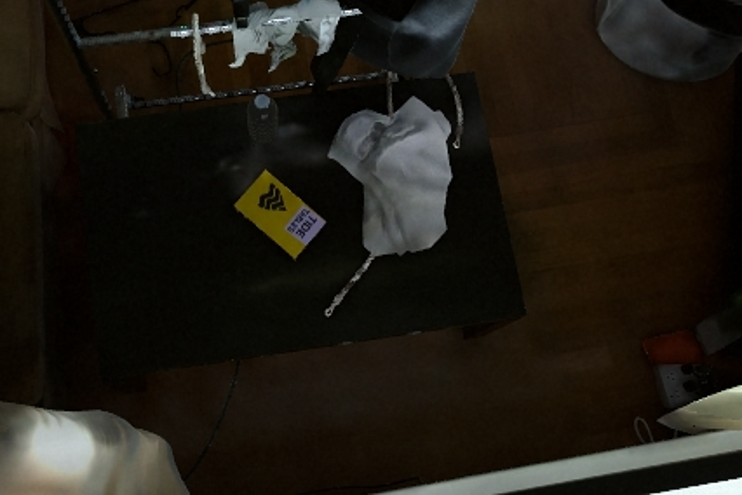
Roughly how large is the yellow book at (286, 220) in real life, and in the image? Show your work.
Actual span ≈ 17.7 cm
Endpoints: (249, 188), (311, 242)
Span in pixels = √((311 − 249)² + (242 − 188)²) = 82 px
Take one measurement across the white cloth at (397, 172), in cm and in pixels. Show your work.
Actual span ≈ 30.9 cm
Endpoints: (382, 115), (419, 250)
Span in pixels = √((419 − 382)² + (250 − 115)²) = 140 px
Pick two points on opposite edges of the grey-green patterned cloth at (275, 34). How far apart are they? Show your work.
Actual span ≈ 19.6 cm
Endpoints: (233, 42), (337, 23)
Span in pixels = √((337 − 233)² + (42 − 23)²) = 106 px
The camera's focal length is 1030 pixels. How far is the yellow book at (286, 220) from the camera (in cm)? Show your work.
Depth = focal length × actual span ÷ span in pixels = 1030 × 17.7 ÷ 82 = 222.3 cm
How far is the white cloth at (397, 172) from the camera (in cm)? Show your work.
Depth = focal length × actual span ÷ span in pixels = 1030 × 30.9 ÷ 140 = 227.3 cm
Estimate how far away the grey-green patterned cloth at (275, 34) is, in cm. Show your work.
Depth = focal length × actual span ÷ span in pixels = 1030 × 19.6 ÷ 106 = 190.5 cm
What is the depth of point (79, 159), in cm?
224.5
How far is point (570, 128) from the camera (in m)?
2.777
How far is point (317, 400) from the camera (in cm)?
256.3
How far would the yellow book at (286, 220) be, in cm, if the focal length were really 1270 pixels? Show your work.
Depth = focal length × actual span ÷ span in pixels = 1270 × 17.7 ÷ 82 = 274.1 cm
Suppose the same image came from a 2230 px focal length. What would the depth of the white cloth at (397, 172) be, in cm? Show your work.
Depth = focal length × actual span ÷ span in pixels = 2230 × 30.9 ÷ 140 = 492.2 cm
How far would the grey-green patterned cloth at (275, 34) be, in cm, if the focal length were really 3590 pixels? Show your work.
Depth = focal length × actual span ÷ span in pixels = 3590 × 19.6 ÷ 106 = 663.8 cm
